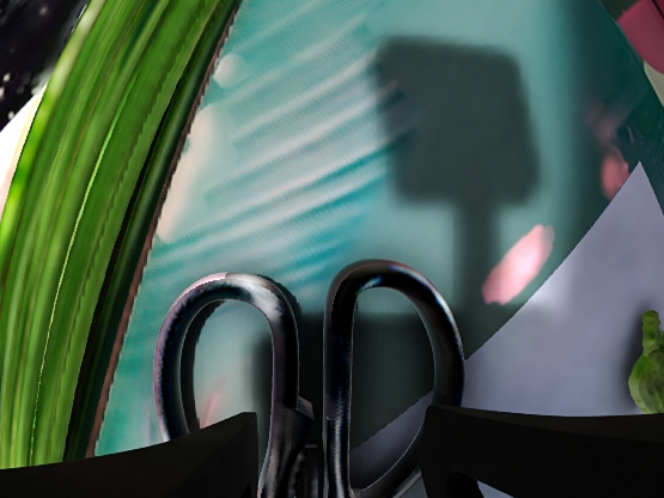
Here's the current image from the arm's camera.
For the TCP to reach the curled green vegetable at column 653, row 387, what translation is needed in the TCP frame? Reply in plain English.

It's 127mm right, 19mm down and 27mm forward.

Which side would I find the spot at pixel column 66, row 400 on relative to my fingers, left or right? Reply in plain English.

Left!

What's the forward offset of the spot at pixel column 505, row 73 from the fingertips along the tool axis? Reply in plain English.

I'd say 41mm.

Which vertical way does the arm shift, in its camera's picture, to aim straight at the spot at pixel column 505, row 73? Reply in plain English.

Move the hand up.

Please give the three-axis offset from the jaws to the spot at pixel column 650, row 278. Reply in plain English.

The spot at pixel column 650, row 278 is 131mm right, 20mm up and 41mm forward.

